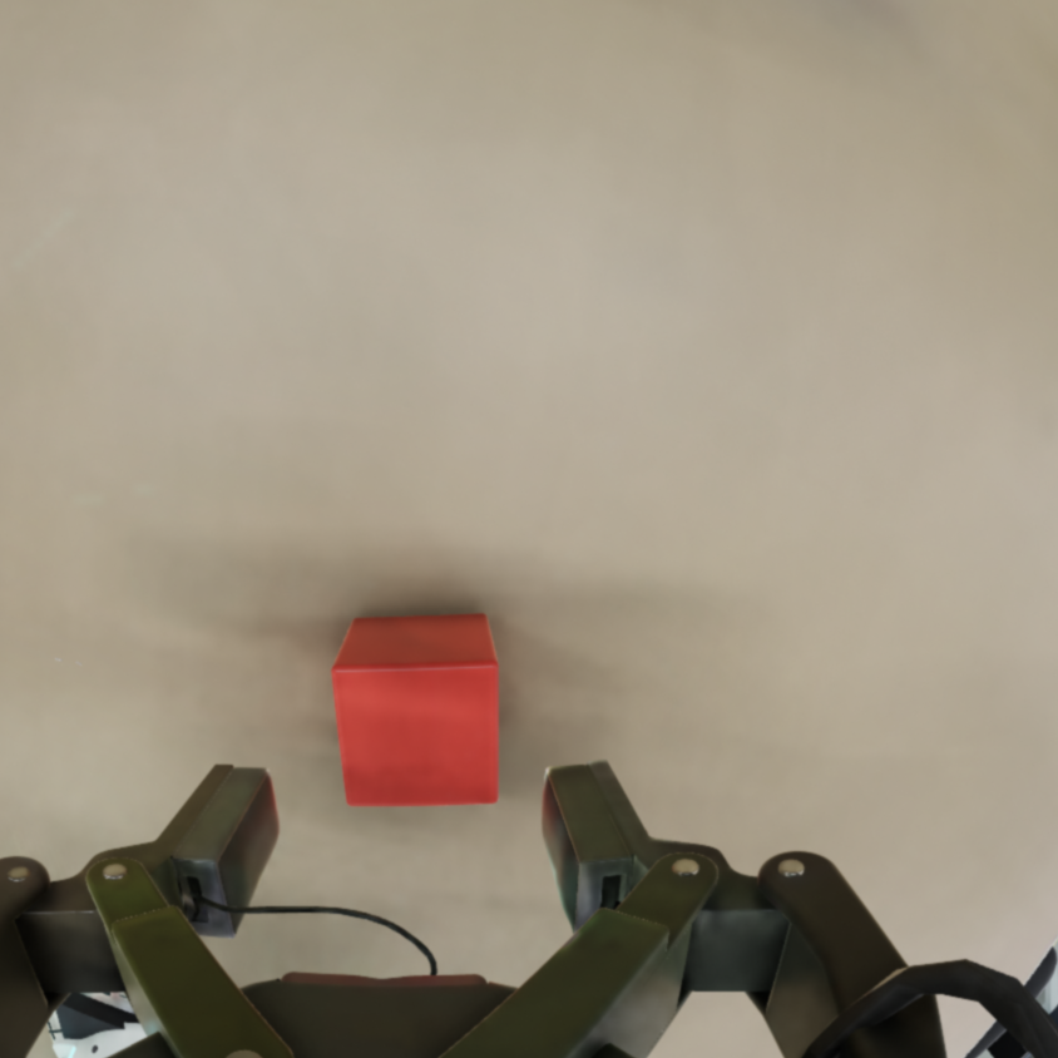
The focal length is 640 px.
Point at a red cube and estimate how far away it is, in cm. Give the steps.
Pixel: (428, 742)
Edge pixels: (336, 713), (498, 708)
Size in pixels = √((498 − 336)² + (713 − 708)²) = 162 px
Real size ≈ 4.8 cm
Distance = focal length × real size ÷ size in pixels = 640 × 4.8 ÷ 162 = 19.0 cm
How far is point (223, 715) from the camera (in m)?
0.24
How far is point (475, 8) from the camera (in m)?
0.19
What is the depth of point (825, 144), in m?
0.20
